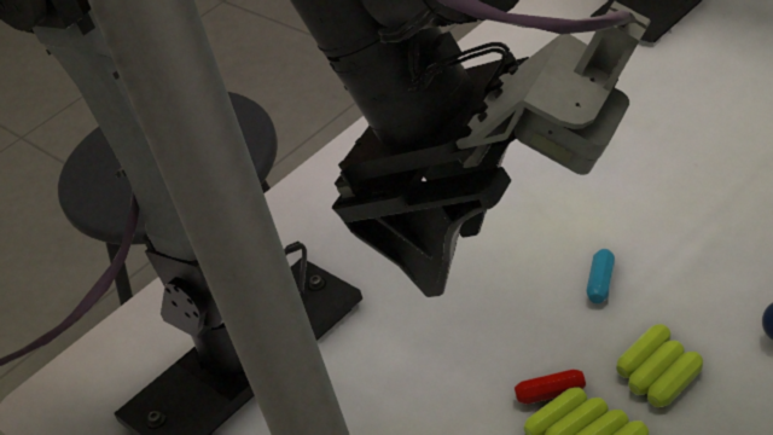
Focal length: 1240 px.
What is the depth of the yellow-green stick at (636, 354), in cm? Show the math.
True size ≈ 5.1 cm
Edges: (618, 372), (666, 327)
Apparent size = √((666 − 618)² + (372 − 327)²) = 66 px
Depth = focal length × true size ÷ apparent size = 1240 × 5.1 ÷ 66 = 95.8 cm
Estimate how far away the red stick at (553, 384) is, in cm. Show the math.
True size ≈ 5.2 cm
Edges: (515, 395), (584, 377)
Apparent size = √((584 − 515)² + (395 − 377)²) = 71 px
Depth = focal length × true size ÷ apparent size = 1240 × 5.2 ÷ 71 = 90.8 cm
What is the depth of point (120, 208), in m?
1.68
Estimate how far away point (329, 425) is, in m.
0.33
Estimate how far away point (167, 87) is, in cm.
25.2
